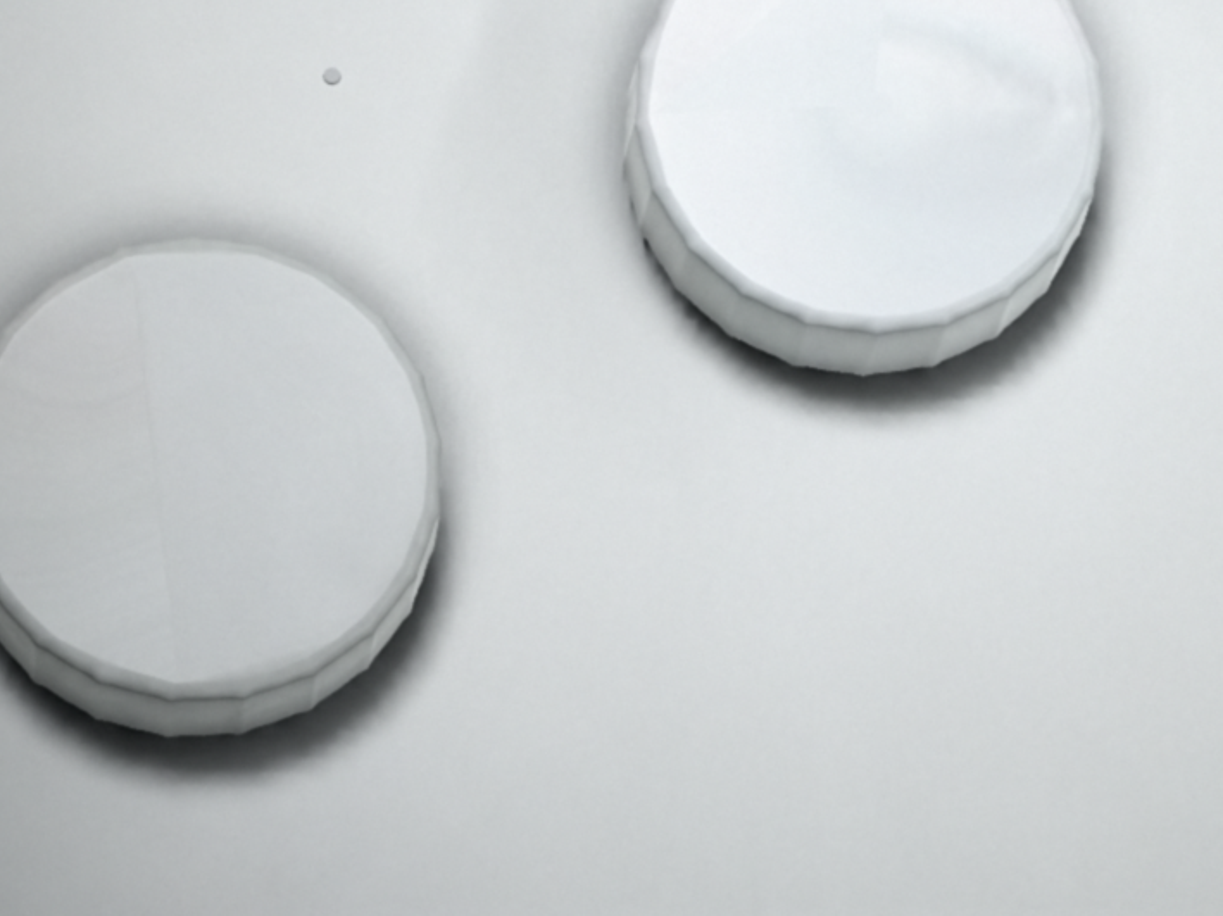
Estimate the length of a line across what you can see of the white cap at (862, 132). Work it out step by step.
Actual span ≈ 4.0 cm
Opposite edges: (636, 65), (1091, 201)
Span in the image = sqrt((1091 - 636)^2 + (201 - 65)^2) = 475 px
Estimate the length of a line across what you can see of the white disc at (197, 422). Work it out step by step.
Actual span ≈ 4.1 cm
Opposite edges: (197, 236), (197, 734)
Span in the image = 734 - 236 = 498 px
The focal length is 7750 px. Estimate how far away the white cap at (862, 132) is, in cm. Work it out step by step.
Depth = focal length * actual span / span in the image = 7750 * 4.0 / 475 = 65.3 cm
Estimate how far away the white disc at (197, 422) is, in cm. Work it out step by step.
Depth = focal length * actual span / span in the image = 7750 * 4.1 / 498 = 63.8 cm
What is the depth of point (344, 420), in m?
0.63
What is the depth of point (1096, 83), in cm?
64.9
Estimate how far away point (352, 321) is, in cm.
63.3
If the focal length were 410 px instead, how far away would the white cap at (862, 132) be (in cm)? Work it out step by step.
Depth = focal length * actual span / span in the image = 410 * 4.0 / 475 = 3.5 cm
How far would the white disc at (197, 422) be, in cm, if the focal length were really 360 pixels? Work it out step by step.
Depth = focal length * actual span / span in the image = 360 * 4.1 / 498 = 3.0 cm
